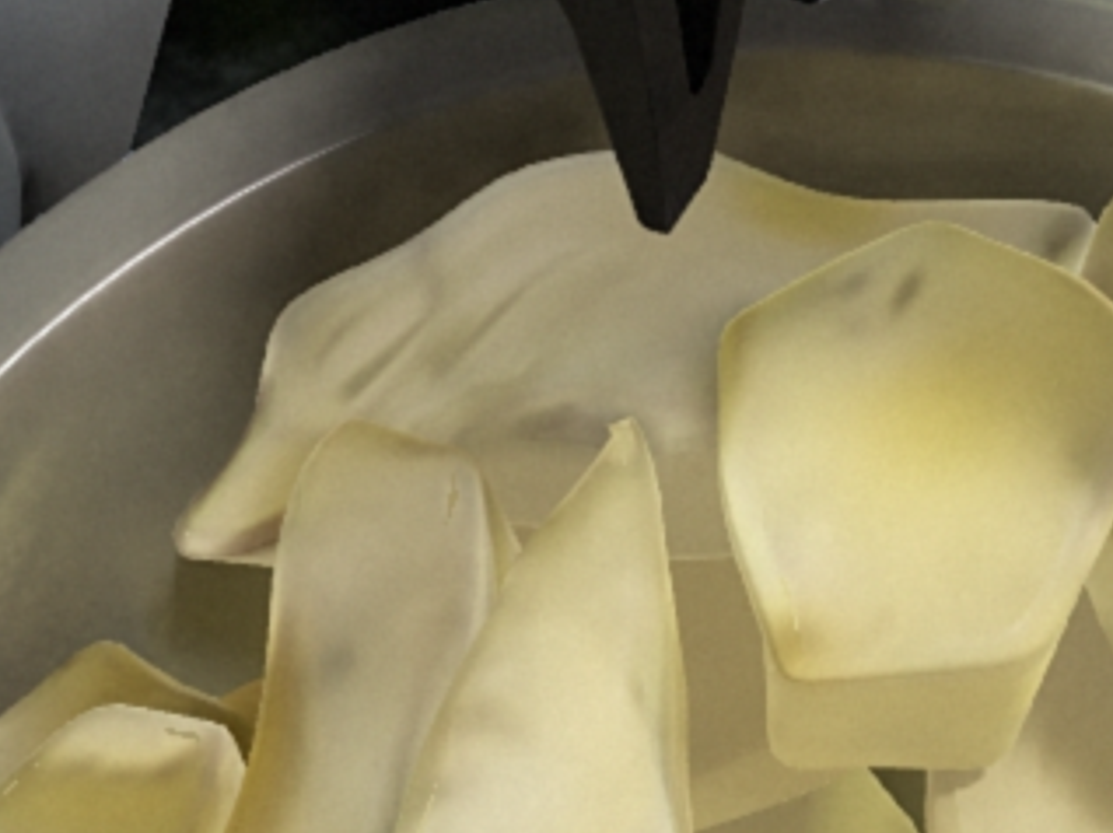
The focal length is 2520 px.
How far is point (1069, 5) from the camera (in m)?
0.361
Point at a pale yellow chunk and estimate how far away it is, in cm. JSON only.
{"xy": [908, 638], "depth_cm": 28.1}
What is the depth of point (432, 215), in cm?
37.4
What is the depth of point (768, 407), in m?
0.298
